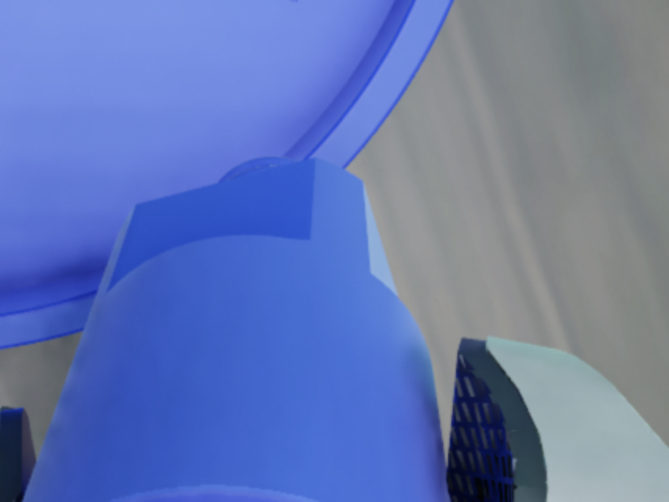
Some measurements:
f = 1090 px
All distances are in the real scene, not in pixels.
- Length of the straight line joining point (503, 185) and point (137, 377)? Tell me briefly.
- Looks like 236 millimeters.
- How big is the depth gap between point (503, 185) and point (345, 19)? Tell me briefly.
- Point (503, 185) is farther by 124 millimeters.
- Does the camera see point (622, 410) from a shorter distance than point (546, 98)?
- Yes.
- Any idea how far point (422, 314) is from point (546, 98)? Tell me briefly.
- Approximately 74 millimeters.
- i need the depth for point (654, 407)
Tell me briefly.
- 347 millimeters or so.
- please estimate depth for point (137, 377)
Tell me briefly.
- It's about 100 millimeters away.
